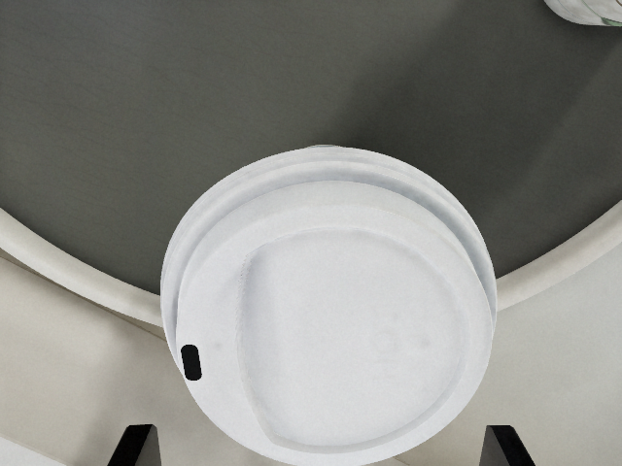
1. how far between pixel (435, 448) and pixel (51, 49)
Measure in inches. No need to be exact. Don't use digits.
thirteen inches
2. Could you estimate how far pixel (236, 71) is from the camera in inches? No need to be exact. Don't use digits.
eight inches
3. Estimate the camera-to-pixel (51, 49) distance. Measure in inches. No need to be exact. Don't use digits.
eight inches
